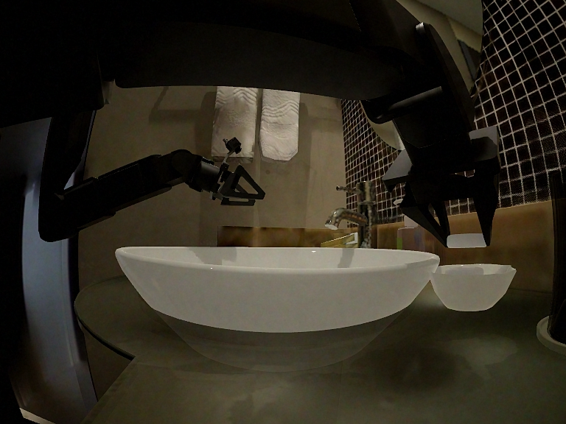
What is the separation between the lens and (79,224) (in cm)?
41.9

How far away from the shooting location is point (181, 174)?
1.578ft

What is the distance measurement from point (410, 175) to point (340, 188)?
0.346 m

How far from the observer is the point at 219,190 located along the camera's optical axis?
0.472 m

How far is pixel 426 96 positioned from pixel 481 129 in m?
0.068

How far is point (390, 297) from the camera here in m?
0.187

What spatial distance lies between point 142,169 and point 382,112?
476mm

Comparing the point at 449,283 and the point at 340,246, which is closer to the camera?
the point at 449,283

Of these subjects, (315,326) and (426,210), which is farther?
(426,210)

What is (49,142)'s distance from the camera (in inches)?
14.89

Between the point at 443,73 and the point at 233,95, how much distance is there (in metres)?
0.688

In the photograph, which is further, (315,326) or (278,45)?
(315,326)

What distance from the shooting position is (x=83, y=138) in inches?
17.43

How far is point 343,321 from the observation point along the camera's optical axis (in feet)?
0.600

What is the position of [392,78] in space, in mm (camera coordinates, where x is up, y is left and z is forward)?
(74, -60, 121)

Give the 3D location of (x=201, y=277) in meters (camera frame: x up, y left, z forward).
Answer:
(-0.043, 0.053, 0.161)

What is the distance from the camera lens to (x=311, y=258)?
56.6 cm
